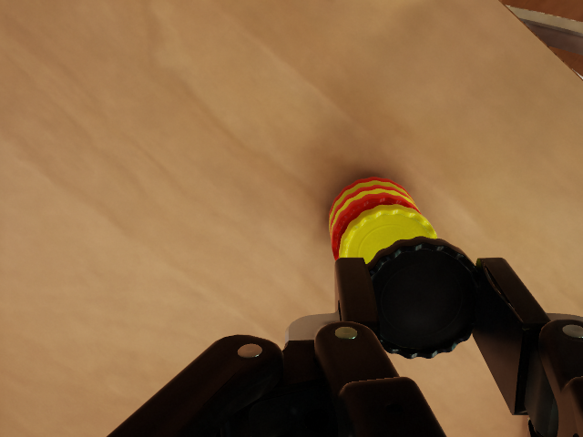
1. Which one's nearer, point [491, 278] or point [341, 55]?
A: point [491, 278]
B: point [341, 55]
A
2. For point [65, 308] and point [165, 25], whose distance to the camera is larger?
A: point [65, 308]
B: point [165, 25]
A
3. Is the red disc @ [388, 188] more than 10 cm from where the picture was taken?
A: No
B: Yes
B
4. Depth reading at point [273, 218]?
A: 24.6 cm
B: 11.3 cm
A
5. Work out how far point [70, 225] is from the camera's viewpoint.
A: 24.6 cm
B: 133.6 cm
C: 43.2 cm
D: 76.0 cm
A
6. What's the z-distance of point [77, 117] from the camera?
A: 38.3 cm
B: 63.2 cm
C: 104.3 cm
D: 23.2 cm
D
